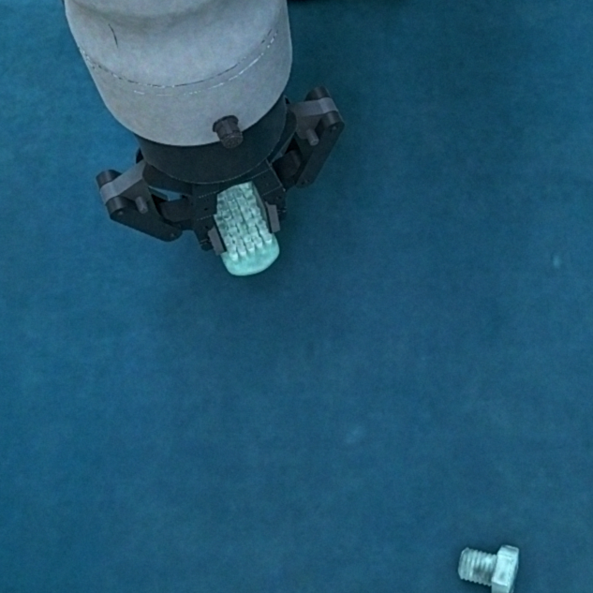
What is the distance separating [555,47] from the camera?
0.70m

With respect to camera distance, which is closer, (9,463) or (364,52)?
(9,463)

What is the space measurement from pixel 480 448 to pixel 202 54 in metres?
0.34

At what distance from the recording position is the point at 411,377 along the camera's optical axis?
624 millimetres

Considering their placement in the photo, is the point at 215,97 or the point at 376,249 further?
the point at 376,249

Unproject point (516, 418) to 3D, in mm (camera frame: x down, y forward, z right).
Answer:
(76, 609, 138)

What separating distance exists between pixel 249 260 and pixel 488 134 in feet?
0.69

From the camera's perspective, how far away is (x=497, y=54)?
2.314 ft

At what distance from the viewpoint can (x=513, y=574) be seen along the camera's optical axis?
1.843ft

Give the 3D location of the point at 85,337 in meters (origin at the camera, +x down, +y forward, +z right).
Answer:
(0.028, 0.651, -0.141)

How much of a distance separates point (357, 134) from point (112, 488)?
29.5 cm

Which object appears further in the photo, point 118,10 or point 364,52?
point 364,52

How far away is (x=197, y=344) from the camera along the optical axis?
64.3cm

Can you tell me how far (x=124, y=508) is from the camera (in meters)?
0.61

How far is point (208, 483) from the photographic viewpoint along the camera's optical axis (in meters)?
0.61

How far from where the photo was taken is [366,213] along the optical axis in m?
0.67

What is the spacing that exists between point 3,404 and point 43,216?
0.14 m
